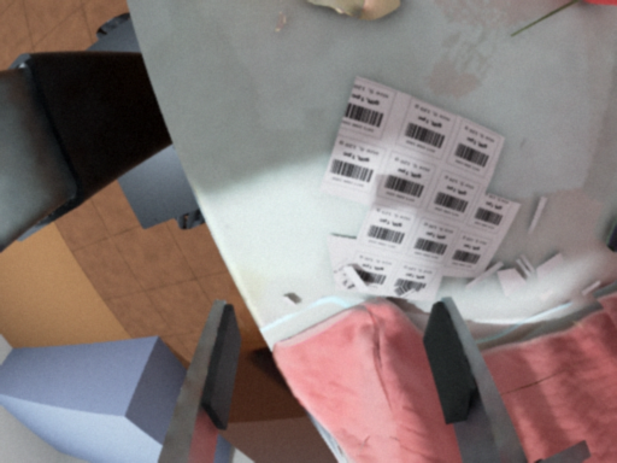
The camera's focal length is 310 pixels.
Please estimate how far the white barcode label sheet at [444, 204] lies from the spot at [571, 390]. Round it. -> 25 cm
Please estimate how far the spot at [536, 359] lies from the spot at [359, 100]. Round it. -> 32 cm
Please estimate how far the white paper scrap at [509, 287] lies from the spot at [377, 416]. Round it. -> 17 cm
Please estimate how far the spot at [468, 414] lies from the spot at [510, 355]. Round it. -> 27 cm
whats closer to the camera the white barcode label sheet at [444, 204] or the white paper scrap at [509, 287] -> the white barcode label sheet
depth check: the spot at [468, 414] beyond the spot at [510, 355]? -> no
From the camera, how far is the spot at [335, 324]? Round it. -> 26 cm
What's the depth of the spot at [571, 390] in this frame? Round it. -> 20 cm
